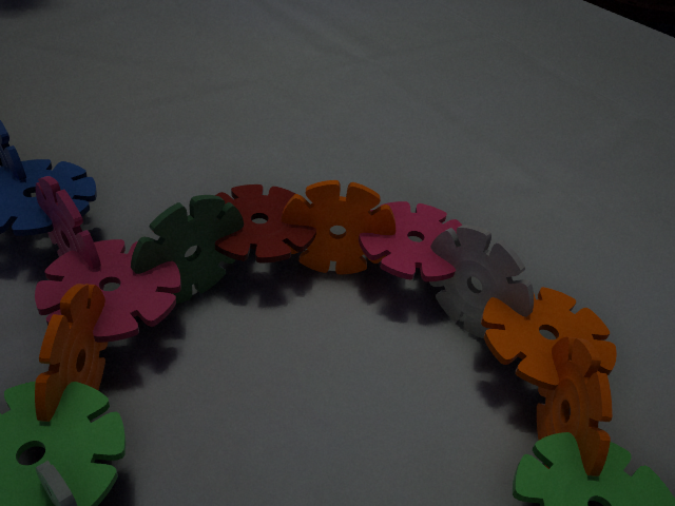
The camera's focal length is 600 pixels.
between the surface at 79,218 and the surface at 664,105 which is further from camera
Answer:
The surface at 664,105.
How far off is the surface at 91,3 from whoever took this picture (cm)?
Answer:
Around 31.5 centimeters.
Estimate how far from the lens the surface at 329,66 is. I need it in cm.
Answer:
About 29.0 centimeters.
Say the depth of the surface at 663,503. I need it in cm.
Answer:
Depth: 11.7 centimeters.
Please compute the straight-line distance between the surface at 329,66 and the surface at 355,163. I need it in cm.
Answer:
Around 8.4 centimeters, point to point.
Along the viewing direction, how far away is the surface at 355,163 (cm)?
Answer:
It's about 22.8 centimeters away.
